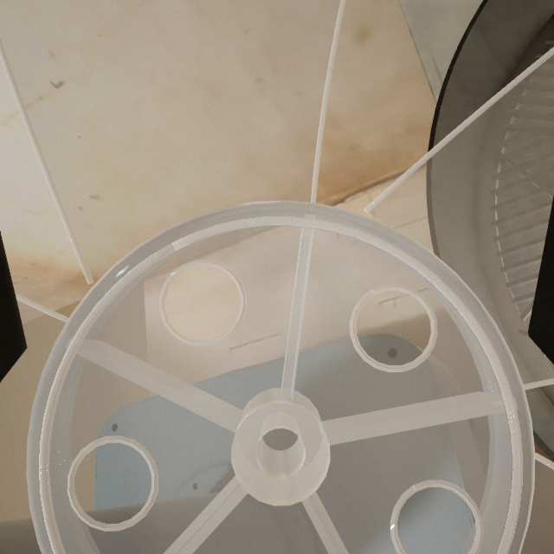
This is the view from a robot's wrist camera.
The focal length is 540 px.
From where this photo was taken, how far away is the point at (378,81)?
A: 89.8 cm B: 43.8 cm
A
Please tell me the depth of the point at (332,165) as seen from the camera.
A: 32.1 cm B: 59.4 cm C: 17.3 cm D: 110.1 cm
D
Which one is closer to the lens, the point at (2,279) or the point at (338,119), in this image?
A: the point at (338,119) B: the point at (2,279)
B
Give me the range from the camera to the point at (383,22).
A: 140.7 cm B: 251.3 cm C: 78.8 cm D: 44.1 cm
C
